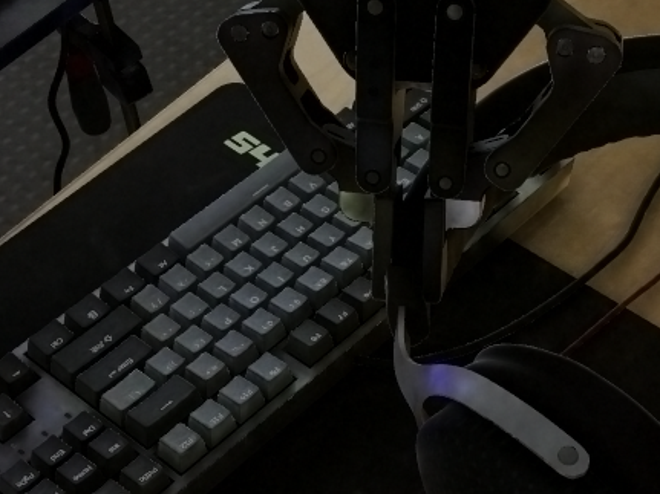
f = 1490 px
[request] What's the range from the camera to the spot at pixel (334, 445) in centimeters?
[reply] Looks like 73 cm.
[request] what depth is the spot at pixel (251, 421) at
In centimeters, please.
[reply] 71 cm from the camera.
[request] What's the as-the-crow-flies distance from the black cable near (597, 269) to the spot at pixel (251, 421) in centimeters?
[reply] ~21 cm
